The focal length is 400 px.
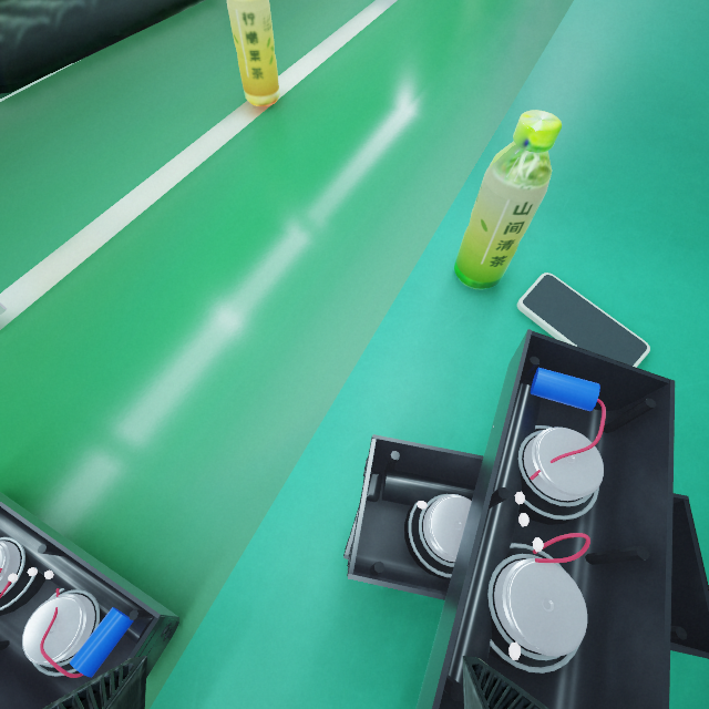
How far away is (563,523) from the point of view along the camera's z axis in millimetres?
258

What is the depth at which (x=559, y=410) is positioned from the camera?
0.30 meters

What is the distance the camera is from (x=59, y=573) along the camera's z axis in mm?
325

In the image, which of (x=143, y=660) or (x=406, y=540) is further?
(x=406, y=540)

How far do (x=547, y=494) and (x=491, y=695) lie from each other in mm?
148

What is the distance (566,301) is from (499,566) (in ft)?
1.25

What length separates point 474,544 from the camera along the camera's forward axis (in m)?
0.20

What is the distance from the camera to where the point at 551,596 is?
8.01 inches

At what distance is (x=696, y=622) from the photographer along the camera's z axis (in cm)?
24.7

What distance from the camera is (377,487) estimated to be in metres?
0.32

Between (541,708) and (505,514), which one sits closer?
(541,708)

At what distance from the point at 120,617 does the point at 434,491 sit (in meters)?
0.24

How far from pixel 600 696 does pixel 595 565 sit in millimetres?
64

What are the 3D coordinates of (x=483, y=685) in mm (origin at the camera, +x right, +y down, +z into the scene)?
(41, 104, 126)

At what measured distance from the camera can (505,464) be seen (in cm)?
25.8

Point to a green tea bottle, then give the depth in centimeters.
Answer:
(509, 218), 41.6 centimeters

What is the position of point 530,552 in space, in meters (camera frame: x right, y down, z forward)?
(0.104, 0.117, 0.237)

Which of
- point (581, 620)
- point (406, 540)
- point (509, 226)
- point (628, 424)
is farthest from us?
point (509, 226)
